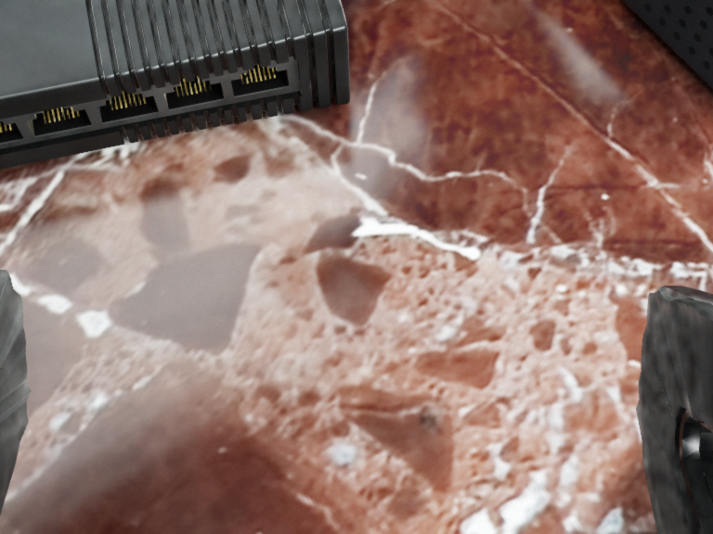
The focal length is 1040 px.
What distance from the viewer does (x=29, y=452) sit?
0.205 meters

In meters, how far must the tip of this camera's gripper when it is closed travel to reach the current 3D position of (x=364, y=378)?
0.110

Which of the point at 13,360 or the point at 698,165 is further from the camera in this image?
the point at 698,165

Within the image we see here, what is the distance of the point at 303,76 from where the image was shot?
0.739 feet

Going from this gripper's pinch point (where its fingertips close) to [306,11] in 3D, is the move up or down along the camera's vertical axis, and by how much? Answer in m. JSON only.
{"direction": "up", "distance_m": 0.062}

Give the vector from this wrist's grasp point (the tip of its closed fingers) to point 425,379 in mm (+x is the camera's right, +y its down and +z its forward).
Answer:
(16, 14, 108)

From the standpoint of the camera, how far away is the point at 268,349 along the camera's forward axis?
214mm

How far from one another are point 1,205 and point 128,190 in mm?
27

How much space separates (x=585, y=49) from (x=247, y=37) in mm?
83

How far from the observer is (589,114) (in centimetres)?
23.8

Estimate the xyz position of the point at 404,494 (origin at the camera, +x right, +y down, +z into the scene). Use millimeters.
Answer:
(9, 44, 201)

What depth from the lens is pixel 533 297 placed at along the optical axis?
0.218 m

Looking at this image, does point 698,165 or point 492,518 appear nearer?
point 492,518

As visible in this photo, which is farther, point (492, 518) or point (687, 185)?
point (687, 185)

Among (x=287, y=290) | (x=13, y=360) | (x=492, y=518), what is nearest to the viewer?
(x=13, y=360)

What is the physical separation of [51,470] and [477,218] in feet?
0.334

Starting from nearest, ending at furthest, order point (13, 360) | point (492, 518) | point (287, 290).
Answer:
point (13, 360) → point (492, 518) → point (287, 290)

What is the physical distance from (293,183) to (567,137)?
63 mm

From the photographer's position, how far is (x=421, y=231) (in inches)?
8.86

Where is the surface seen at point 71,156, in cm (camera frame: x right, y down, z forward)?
(-6.3, -2.5, 23.4)

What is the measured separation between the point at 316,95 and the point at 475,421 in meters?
0.082

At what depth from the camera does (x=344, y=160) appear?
0.233 meters

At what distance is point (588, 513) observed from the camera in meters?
0.199

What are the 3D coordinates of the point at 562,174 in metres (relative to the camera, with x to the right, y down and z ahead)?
(0.046, -0.021, 0.231)

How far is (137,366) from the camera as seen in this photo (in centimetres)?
21.3

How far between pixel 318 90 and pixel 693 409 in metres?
0.162

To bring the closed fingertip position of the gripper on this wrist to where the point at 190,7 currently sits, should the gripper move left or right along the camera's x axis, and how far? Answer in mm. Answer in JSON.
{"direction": "left", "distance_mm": 32}
